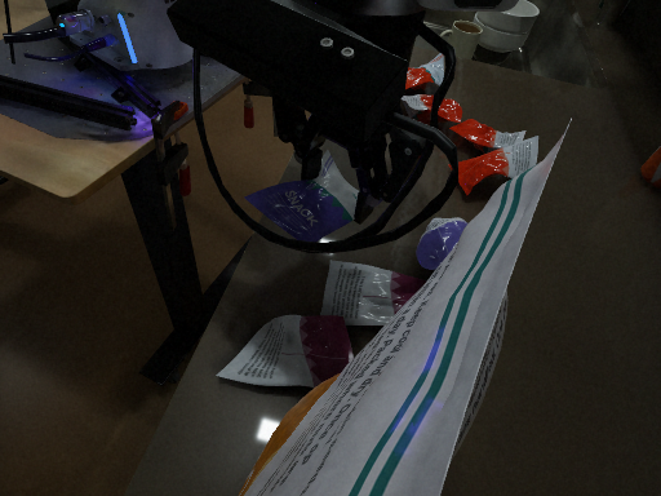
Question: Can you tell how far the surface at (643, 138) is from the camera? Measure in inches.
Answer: 25.6 in

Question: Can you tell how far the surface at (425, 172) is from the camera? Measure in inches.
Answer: 20.8 in

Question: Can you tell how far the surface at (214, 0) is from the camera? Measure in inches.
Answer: 8.4 in

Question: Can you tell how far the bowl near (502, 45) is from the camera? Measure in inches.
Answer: 45.7 in

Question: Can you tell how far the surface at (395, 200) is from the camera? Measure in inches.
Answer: 9.5 in

